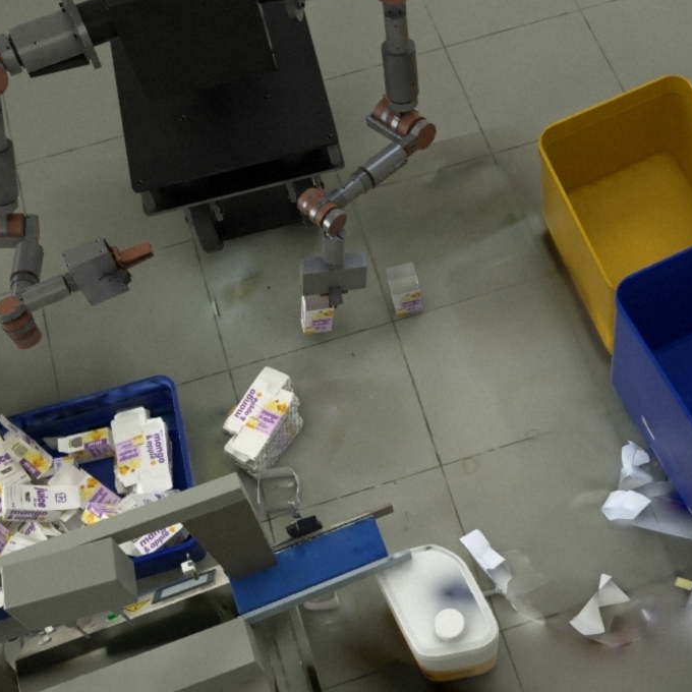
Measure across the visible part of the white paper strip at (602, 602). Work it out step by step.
Actual size ≈ 12.4 cm
Edges: (579, 631), (616, 585)
Size in pixels = √((616 - 579)² + (631 - 585)²) = 59 px
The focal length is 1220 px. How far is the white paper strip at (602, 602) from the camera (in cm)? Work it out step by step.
Distance from the camera = focal length · actual size / size in pixels = 1220 · 12.4 / 59 = 256.4 cm
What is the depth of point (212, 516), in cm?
205.1
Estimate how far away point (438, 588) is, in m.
2.327
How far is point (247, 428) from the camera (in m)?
2.669
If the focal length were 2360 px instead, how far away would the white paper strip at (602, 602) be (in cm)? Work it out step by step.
Distance from the camera = focal length · actual size / size in pixels = 2360 · 12.4 / 59 = 496.0 cm
